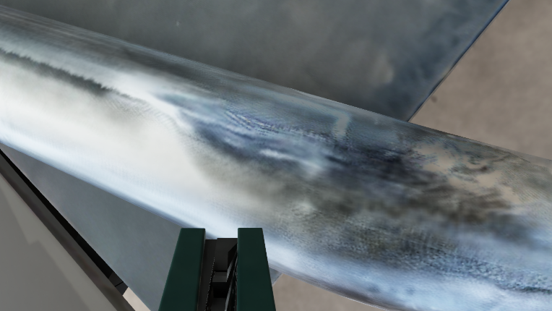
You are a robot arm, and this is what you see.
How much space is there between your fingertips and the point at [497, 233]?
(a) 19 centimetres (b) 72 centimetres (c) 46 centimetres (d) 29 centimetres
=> a
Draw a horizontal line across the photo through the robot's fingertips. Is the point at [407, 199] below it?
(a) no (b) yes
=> a
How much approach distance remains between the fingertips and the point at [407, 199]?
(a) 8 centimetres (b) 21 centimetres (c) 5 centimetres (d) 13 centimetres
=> d
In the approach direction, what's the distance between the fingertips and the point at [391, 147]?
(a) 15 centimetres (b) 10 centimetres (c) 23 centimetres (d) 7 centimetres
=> a
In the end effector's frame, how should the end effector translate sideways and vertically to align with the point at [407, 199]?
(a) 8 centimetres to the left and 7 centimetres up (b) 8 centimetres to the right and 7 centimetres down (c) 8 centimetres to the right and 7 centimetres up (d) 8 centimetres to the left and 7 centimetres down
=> b
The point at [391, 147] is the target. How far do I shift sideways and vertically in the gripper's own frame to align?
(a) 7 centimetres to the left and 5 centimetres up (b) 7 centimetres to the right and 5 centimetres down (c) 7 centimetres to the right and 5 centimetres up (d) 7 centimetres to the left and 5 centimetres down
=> b
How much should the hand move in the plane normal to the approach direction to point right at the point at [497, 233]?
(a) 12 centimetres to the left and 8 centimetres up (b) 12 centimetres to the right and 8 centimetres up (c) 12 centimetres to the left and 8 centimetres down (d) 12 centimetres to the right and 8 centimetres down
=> d
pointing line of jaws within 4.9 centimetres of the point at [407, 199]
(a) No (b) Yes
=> a
